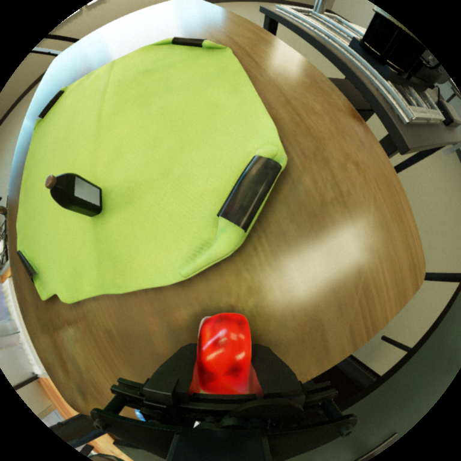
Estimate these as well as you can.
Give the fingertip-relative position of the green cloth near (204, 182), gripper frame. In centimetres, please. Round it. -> Left: 1 centimeter; up: 11 centimeters; forward: 1 centimeter.
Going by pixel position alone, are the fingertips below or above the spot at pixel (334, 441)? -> In the image, the fingertips are above the spot at pixel (334, 441).
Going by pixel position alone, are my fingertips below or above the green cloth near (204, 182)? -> The fingertips appear below the green cloth near (204, 182) in the frame.
